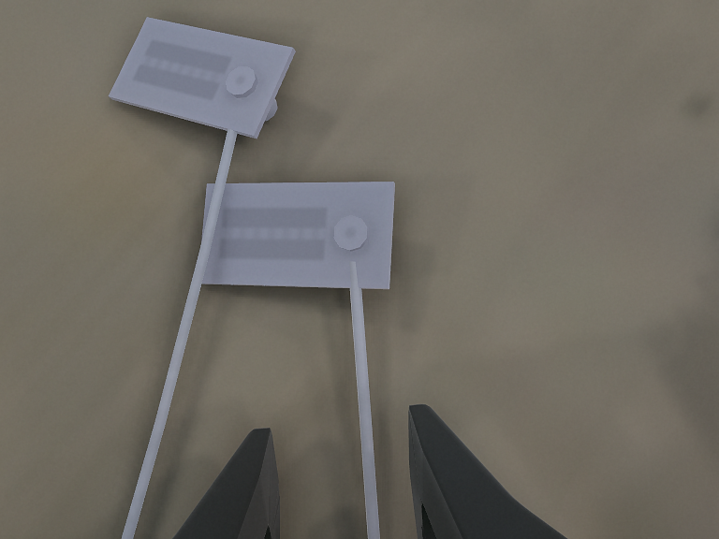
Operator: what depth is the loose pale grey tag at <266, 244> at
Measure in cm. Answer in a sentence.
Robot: The estimated depth of the loose pale grey tag at <266, 244> from the camera is 13.7 centimeters.
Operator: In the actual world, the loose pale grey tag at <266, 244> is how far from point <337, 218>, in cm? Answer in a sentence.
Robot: The 3D distance between the loose pale grey tag at <266, 244> and point <337, 218> comes to 1.5 centimeters.
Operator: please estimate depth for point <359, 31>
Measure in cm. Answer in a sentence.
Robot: The estimated depth of point <359, 31> from the camera is 16.3 centimeters.
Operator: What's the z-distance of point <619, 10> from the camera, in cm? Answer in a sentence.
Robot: The distance between the camera and point <619, 10> comes out to 16.5 centimeters.
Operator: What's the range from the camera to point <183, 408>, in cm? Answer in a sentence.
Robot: Relative to the camera, point <183, 408> sits at a depth of 13.3 centimeters.
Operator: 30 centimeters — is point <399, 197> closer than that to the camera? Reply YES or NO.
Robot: YES.
